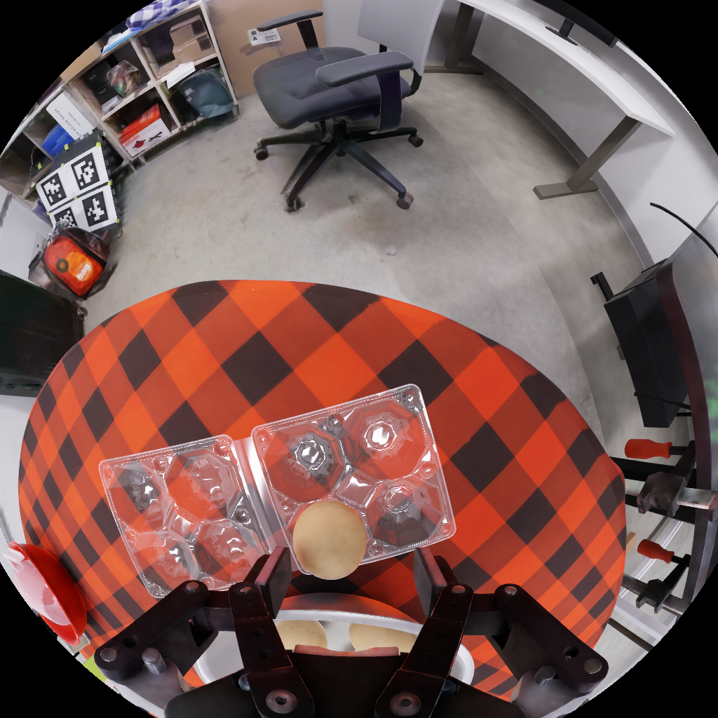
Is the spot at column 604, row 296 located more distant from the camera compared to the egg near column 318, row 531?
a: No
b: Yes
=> b
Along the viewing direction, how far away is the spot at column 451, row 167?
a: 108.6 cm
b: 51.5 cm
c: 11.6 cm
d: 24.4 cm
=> a
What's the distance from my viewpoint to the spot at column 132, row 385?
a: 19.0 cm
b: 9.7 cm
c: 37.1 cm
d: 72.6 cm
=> a
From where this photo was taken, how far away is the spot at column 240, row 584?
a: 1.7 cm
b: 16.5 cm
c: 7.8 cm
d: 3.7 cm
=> c
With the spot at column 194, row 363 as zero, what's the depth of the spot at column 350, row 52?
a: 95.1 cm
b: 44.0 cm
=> b
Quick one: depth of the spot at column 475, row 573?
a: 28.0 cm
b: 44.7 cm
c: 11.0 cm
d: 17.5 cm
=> d
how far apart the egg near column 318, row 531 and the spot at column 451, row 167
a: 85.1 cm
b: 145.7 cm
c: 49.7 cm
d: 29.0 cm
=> b
